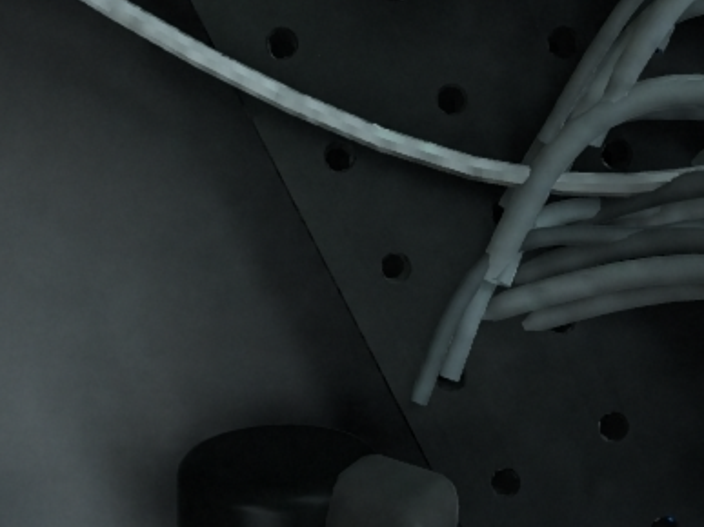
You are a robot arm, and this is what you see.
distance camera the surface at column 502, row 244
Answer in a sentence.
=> It's 138 millimeters away.
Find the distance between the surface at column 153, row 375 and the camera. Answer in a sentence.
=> Its depth is about 157 millimeters.
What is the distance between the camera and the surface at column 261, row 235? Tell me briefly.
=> 156 millimeters, roughly.
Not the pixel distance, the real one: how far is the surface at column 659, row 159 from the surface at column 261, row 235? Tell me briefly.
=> About 86 millimeters, straight-line.
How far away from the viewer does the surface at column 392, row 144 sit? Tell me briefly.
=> Roughly 136 millimeters from the viewpoint.
